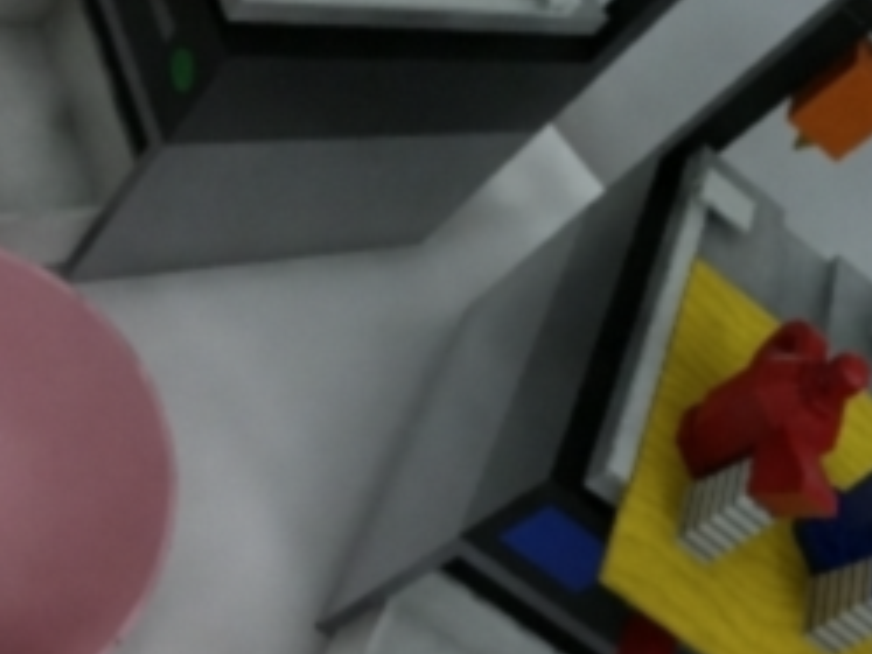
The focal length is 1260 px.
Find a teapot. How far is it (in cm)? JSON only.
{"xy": [782, 396], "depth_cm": 34.7}
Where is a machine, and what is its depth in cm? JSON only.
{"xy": [527, 414], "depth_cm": 42.2}
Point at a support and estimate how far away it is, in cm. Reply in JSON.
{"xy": [712, 519], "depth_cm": 34.2}
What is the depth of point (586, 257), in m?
0.484
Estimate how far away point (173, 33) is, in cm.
40.7
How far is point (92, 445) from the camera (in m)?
0.410
